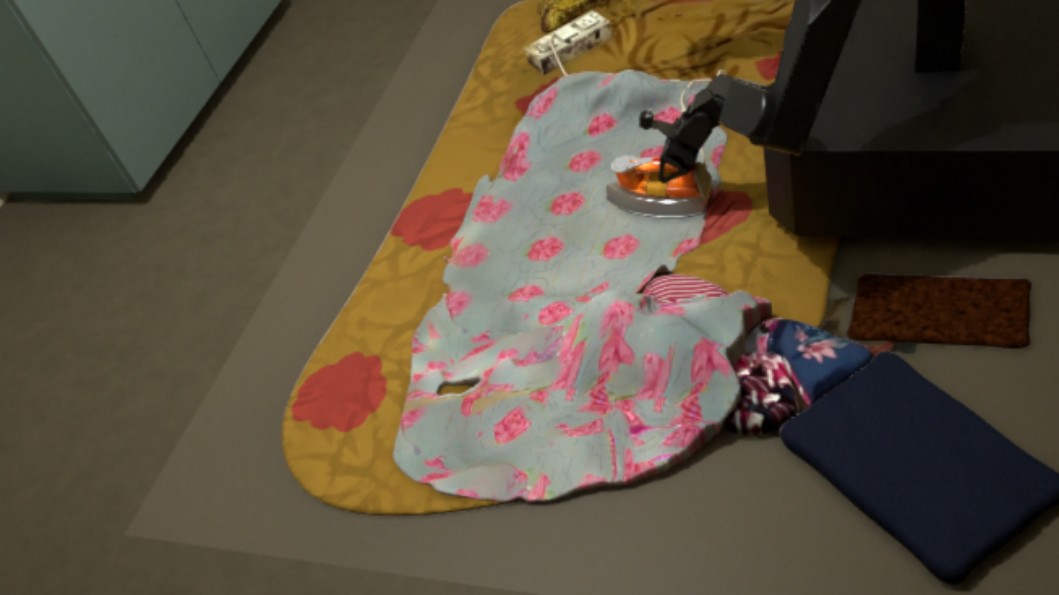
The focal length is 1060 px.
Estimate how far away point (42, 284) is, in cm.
262.9
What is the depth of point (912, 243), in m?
2.064
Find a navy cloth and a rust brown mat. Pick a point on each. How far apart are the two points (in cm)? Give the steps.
Navy cloth: pixel (960, 492), depth ≈ 166.4 cm
Rust brown mat: pixel (899, 315), depth ≈ 194.6 cm
Offset across the image ≈ 30.5 cm
Depth offset = 194.6 - 166.4 = 28.2 cm
Distance = sqrt(offset across the image^2 + depth offset^2) = sqrt(30.5^2 + 28.2^2) = 41.5 cm
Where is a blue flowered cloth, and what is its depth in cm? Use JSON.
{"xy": [818, 355], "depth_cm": 188.8}
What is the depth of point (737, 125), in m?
1.842
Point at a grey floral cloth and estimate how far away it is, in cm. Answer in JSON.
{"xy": [510, 333], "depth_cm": 209.3}
